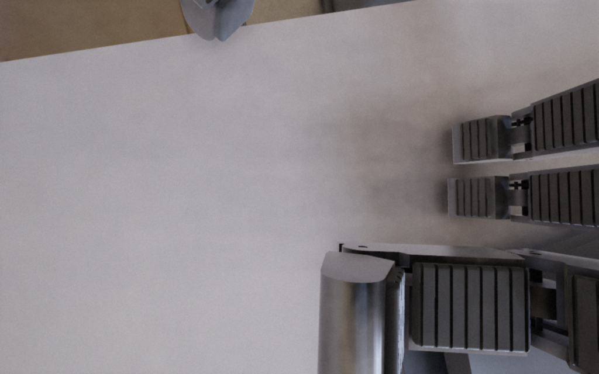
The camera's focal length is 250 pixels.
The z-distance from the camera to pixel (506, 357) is 0.108 m.
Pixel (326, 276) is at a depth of 0.047 m.
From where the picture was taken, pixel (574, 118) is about 0.095 m away.
